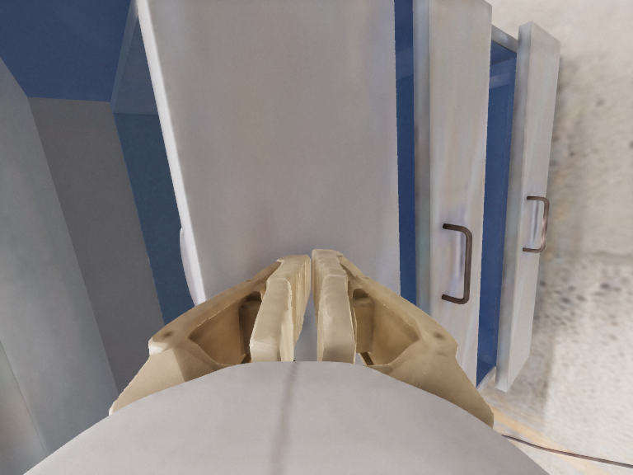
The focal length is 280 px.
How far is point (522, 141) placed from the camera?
1.380 feet

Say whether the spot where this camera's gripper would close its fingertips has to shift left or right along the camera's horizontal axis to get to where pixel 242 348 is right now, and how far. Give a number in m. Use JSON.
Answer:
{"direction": "left", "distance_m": 0.025}

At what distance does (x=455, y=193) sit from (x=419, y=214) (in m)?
0.061

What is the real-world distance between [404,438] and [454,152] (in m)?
0.349

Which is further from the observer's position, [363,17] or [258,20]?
[363,17]

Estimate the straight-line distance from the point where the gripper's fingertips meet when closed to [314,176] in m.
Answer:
0.053

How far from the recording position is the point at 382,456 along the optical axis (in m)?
0.028

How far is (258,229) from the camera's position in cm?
13.8

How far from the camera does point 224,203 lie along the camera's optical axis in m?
0.126

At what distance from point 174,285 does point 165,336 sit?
1.783 feet

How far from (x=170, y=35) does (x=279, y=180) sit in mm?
71

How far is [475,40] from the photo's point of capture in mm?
320

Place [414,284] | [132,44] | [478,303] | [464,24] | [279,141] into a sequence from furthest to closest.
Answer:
[414,284]
[478,303]
[464,24]
[132,44]
[279,141]

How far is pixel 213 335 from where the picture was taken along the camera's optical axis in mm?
89

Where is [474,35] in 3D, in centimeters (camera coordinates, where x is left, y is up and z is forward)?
(-18.1, 23.1, 31.7)

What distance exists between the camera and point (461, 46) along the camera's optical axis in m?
0.302

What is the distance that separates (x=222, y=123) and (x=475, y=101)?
0.342 m

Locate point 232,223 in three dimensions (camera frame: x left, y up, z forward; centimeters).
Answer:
(3.9, 0.7, 13.0)

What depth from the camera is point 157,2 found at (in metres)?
0.101

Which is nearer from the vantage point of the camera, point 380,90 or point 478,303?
point 380,90

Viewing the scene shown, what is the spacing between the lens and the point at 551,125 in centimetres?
49.8

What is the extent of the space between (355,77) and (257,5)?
0.066 metres

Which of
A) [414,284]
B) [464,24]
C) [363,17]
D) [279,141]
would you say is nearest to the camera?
[279,141]

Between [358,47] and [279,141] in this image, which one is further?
[358,47]

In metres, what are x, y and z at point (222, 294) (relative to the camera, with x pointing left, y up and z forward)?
(0.032, -0.019, 0.094)

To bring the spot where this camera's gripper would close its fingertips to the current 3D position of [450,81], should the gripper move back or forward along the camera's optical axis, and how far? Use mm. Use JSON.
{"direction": "forward", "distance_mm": 143}

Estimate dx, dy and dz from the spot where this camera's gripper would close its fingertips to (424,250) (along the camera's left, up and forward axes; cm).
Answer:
(-12.9, 0.4, 16.6)
